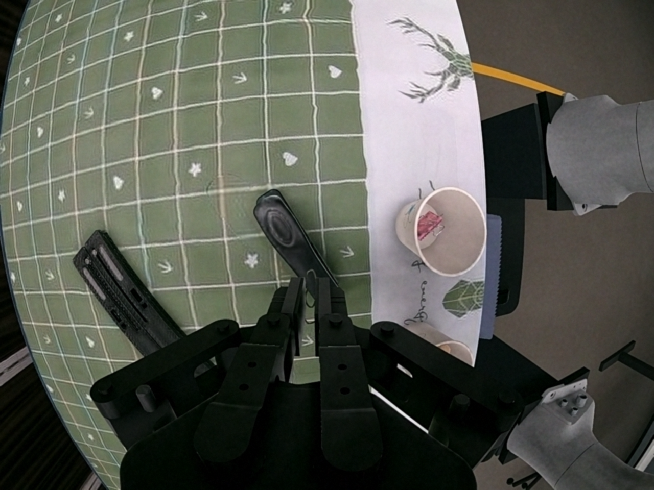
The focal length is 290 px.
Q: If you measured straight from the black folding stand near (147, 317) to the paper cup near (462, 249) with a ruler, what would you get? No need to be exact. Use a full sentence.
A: Measured in 3D, the distance from the black folding stand near (147, 317) to the paper cup near (462, 249) is 34 centimeters.
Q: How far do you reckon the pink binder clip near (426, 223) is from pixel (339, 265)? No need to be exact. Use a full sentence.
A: Going straight from the pink binder clip near (426, 223) to pixel (339, 265) covers 10 centimeters.
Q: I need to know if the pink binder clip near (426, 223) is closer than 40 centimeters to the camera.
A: yes
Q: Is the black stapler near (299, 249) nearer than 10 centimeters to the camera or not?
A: no
